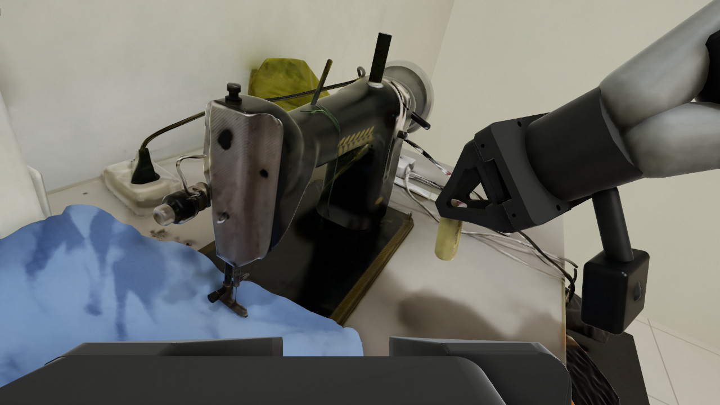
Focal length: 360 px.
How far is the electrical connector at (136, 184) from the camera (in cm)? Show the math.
True size ≈ 6.6 cm
Endpoints: (121, 200), (157, 164)
Size in the image = √((157 - 121)² + (200 - 164)²) = 51 px
Depth = focal length × true size / size in the image = 360 × 6.6 / 51 = 46.6 cm
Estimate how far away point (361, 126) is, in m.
0.373
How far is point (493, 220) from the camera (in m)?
0.249
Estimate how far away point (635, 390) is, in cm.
87.9
